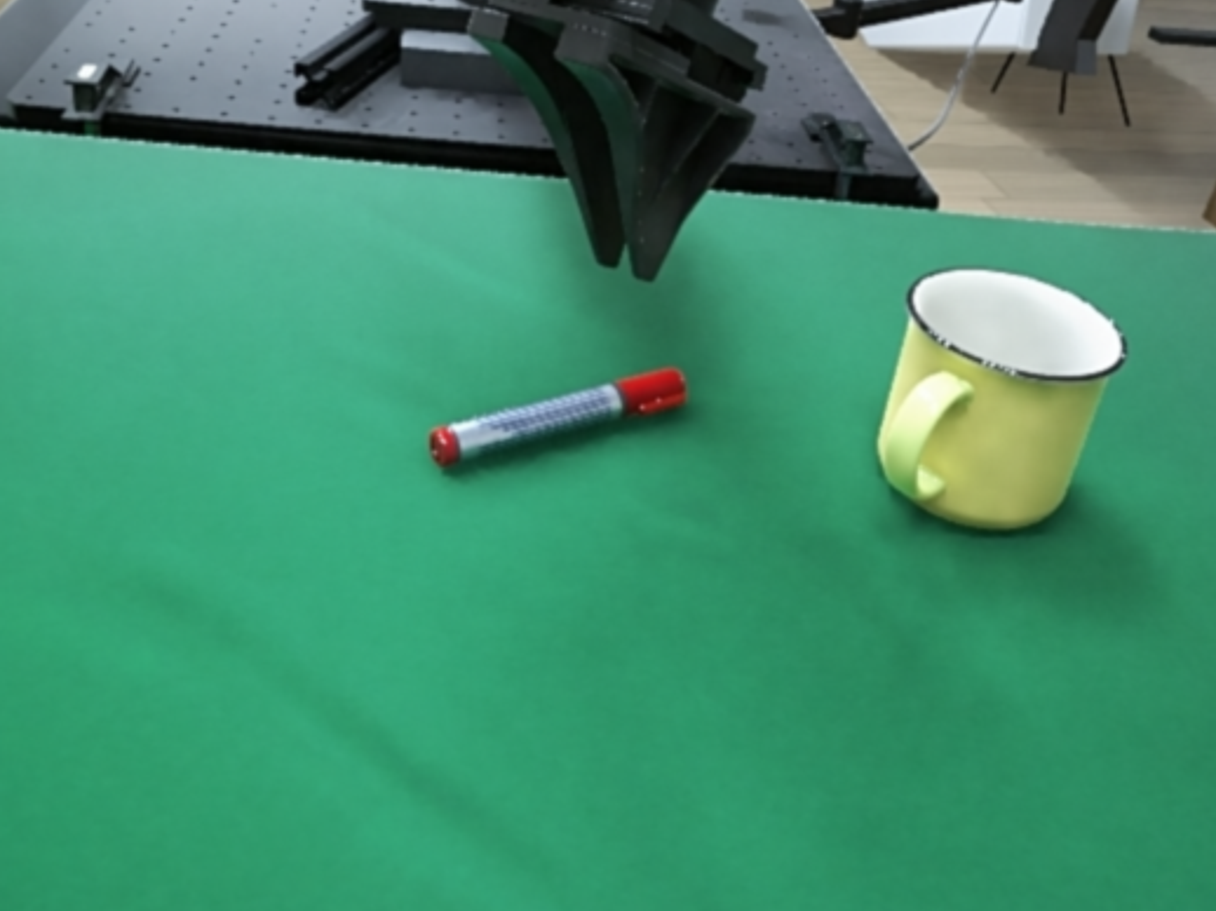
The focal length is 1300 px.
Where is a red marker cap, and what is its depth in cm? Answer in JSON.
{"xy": [649, 393], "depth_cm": 60.8}
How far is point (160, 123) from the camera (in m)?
0.840
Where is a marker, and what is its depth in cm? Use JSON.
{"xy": [592, 412], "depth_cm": 59.1}
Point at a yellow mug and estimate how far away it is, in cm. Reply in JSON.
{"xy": [1036, 365], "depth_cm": 61.0}
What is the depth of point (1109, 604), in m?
0.545
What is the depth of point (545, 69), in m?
0.486
